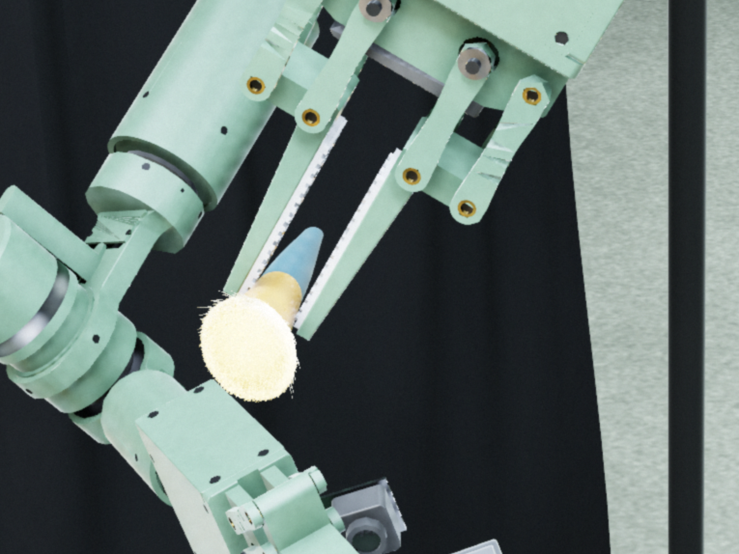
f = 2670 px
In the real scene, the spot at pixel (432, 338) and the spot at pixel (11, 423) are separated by 0.4 m, point to point.
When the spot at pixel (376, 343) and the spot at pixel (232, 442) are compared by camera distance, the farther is the spot at pixel (376, 343).
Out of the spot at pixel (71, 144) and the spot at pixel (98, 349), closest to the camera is the spot at pixel (98, 349).
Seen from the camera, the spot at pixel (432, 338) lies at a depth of 2.3 m.
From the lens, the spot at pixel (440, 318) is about 2.3 m away.
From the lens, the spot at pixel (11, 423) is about 2.1 m away.
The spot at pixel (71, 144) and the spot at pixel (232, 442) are 1.0 m apart.
